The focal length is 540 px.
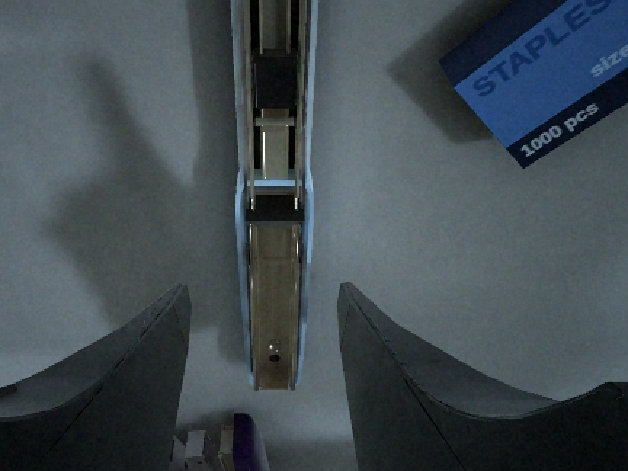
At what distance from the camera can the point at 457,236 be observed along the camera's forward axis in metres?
0.16

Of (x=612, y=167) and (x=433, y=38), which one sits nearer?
(x=433, y=38)

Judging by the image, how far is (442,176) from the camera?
14.1 centimetres

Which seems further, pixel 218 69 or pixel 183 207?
pixel 183 207

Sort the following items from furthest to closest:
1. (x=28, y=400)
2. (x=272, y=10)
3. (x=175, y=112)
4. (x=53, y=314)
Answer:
1. (x=53, y=314)
2. (x=175, y=112)
3. (x=272, y=10)
4. (x=28, y=400)

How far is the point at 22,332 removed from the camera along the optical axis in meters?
0.17

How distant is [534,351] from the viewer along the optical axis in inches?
7.76

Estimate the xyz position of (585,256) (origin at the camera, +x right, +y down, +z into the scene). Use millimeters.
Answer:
(80, 6, 165)

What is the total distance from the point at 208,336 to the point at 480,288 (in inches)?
3.56

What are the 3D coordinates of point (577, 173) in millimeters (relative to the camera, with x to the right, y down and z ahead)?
(68, -16, 144)

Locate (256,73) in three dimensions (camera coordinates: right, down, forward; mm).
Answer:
(-11, -31, 103)

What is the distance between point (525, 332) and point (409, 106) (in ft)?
0.33

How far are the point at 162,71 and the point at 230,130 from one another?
0.02m

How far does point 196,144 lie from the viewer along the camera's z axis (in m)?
0.13

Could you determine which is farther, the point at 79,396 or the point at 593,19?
the point at 593,19

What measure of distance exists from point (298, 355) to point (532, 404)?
0.12 m

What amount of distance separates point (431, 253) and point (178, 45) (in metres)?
0.09

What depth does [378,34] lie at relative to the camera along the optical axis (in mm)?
115

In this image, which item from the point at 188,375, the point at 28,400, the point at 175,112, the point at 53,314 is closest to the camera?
the point at 28,400

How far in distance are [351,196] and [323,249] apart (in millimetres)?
20

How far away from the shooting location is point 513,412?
6.3 cm

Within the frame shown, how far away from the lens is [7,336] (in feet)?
0.58

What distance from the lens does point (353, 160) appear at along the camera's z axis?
0.447 feet
